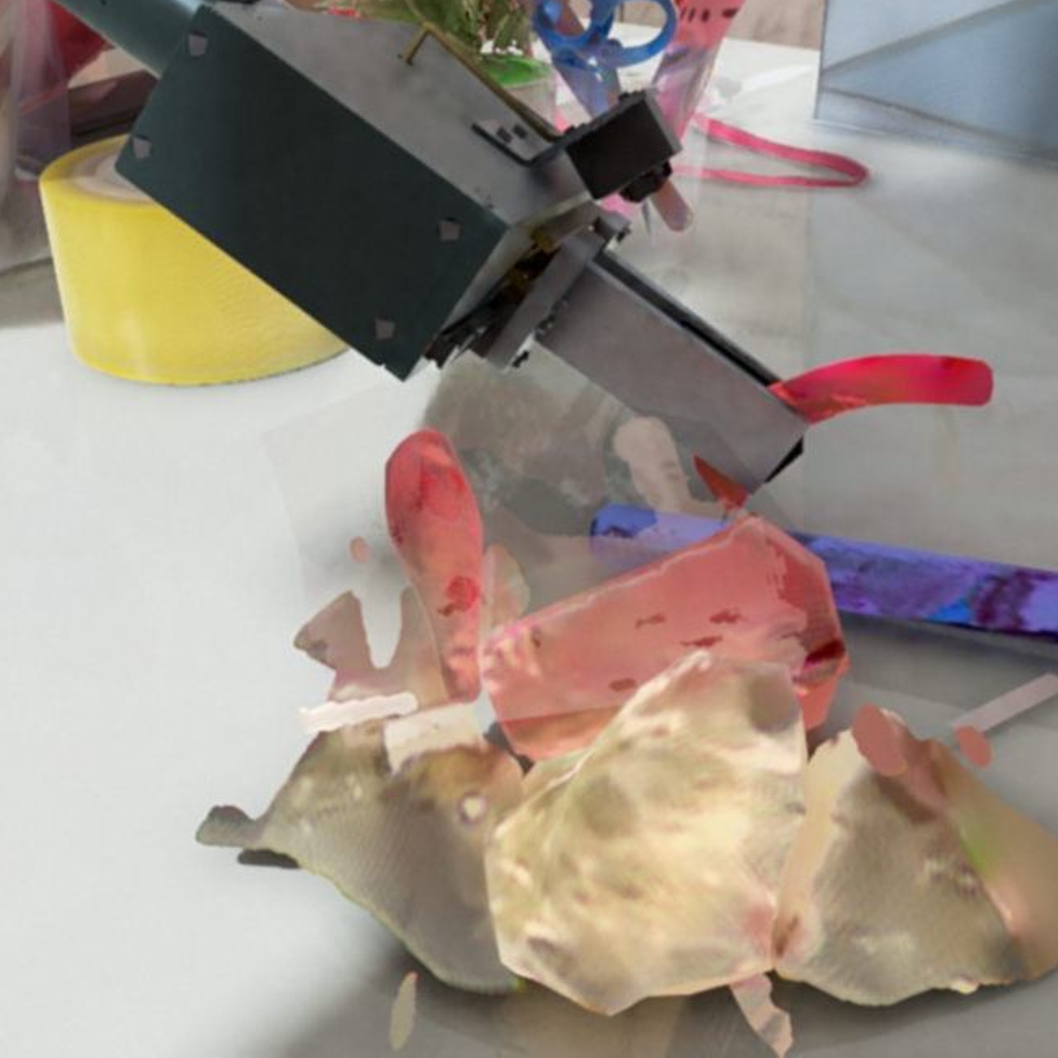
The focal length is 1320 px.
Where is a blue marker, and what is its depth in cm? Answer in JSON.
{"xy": [866, 569], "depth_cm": 31.8}
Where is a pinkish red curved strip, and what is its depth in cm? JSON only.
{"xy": [954, 379], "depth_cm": 33.9}
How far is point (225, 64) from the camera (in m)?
0.286
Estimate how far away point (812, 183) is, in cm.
64.8
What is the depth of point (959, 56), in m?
0.690
